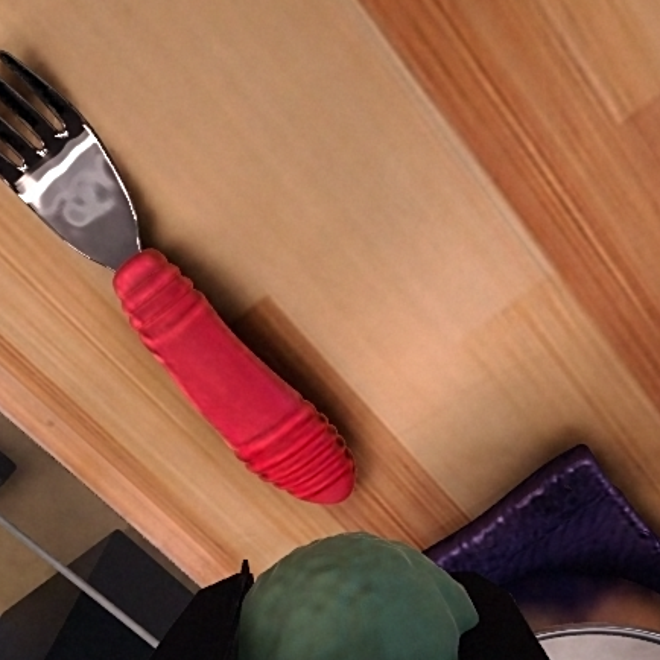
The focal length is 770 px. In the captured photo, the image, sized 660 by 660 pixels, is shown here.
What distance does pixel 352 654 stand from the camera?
119 millimetres

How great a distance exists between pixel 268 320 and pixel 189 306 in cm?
2.3

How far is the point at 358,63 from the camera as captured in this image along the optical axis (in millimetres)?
173

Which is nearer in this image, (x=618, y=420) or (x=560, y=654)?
(x=618, y=420)

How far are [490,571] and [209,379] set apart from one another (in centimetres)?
9.8

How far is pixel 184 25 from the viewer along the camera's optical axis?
17.3cm

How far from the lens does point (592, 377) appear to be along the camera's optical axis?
0.645ft

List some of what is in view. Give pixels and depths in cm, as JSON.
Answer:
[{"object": "fork", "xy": [271, 423], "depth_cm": 19.1}]

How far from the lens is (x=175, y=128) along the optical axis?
182mm

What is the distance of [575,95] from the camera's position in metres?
0.172

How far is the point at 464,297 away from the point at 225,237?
2.39 inches

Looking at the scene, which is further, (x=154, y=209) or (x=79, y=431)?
(x=79, y=431)

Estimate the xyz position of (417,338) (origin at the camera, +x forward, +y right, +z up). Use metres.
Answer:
(0.196, 0.023, -0.002)

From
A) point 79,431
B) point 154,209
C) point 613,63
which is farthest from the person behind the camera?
point 79,431

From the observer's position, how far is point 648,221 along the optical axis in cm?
18.1

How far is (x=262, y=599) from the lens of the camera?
0.135 metres

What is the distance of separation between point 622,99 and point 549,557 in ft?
0.405

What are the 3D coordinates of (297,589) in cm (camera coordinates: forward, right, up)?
(13.0, -0.6, -4.5)
